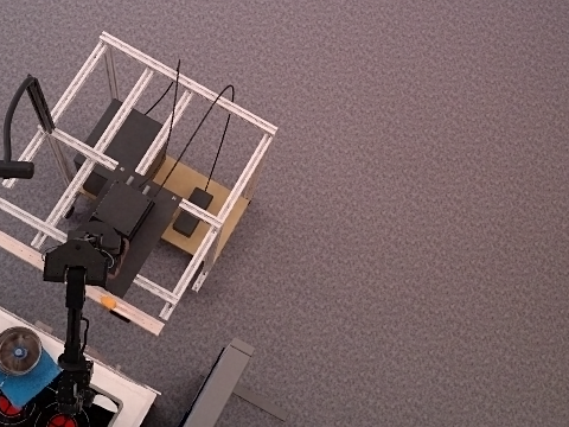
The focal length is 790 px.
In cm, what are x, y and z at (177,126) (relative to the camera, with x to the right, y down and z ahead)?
(-33.5, -27.2, 246.9)

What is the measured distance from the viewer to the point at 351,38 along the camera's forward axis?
8.647 ft

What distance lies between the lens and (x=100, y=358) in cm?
178.2

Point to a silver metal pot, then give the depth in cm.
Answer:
(1,359), 159.9 cm

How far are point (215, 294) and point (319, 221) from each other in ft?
1.300

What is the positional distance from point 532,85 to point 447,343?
0.937 m

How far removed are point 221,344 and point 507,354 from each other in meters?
0.880

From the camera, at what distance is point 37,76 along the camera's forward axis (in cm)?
244.6

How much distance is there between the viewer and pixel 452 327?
7.967ft

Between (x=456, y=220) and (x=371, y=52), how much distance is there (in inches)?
24.48

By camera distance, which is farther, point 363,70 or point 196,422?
point 363,70

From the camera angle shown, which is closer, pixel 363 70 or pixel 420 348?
pixel 420 348

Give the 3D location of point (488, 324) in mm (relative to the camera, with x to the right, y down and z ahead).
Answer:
(631, 342, 2448)

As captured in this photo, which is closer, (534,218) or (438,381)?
(438,381)

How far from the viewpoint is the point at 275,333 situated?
2346 mm

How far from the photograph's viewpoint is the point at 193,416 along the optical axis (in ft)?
4.513

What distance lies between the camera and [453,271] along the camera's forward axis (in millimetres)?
2476

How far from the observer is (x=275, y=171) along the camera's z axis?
247.7cm
